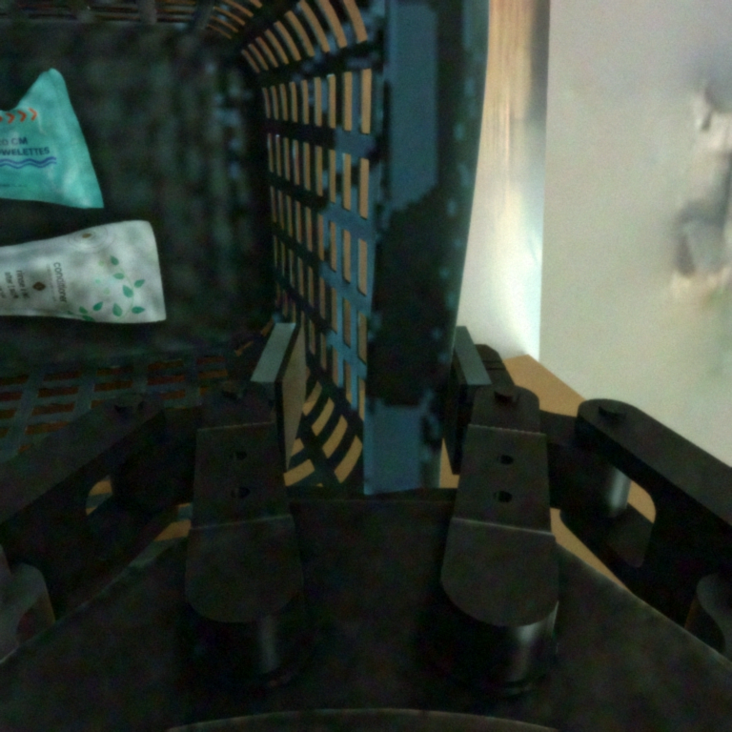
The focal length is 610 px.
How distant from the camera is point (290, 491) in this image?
3.65 inches

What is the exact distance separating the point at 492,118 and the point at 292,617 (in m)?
0.523

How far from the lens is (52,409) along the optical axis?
51.0 cm

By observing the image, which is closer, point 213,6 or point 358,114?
point 358,114

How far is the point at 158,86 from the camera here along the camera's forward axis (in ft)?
1.362

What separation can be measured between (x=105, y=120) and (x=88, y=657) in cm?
42.8

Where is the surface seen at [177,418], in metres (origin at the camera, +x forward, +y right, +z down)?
(0.118, -0.036, 0.010)

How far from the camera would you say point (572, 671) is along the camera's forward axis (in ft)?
0.208

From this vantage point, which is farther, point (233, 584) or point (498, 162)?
point (498, 162)

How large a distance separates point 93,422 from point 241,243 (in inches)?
15.08

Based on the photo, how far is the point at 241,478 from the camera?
0.083 meters

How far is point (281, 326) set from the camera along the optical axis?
6.02 inches

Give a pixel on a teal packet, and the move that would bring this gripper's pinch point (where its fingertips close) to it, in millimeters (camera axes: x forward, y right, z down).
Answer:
[29,159], offset (223, -210, -129)

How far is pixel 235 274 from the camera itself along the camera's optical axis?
1.576ft

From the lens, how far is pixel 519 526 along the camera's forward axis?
75mm

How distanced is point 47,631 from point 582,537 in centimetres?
8.9

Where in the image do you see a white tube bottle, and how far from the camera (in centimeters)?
(50, 274), 40.9 centimeters

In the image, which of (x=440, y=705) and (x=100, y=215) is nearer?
(x=440, y=705)

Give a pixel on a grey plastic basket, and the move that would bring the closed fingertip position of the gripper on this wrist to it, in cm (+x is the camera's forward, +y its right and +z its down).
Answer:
[201,90], offset (26.6, -11.5, -19.1)

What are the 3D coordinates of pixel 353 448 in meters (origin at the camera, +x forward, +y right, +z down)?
(0.503, -0.011, 0.068)
